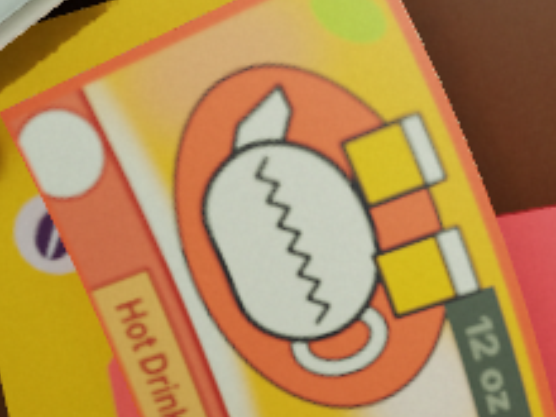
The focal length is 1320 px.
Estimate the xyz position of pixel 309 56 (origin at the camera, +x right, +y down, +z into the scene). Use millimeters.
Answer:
(4, -20, 180)

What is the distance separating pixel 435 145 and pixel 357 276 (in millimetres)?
22

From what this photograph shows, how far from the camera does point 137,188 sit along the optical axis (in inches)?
7.30

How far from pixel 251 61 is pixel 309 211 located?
2.2cm

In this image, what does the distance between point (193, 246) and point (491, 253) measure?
4.2 centimetres

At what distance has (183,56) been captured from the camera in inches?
7.14

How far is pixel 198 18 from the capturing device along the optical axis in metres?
0.18

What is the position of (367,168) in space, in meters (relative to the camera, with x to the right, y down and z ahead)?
(0.012, -0.006, 0.182)

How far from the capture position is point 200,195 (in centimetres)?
18.5

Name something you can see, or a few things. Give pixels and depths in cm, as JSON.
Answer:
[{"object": "orange printed paper", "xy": [344, 198], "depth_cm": 18.3}]

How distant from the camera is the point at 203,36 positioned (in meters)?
0.18

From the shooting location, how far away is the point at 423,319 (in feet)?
0.61

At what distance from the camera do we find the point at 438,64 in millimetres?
184

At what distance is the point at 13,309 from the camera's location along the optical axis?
0.635ft

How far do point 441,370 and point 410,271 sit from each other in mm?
15
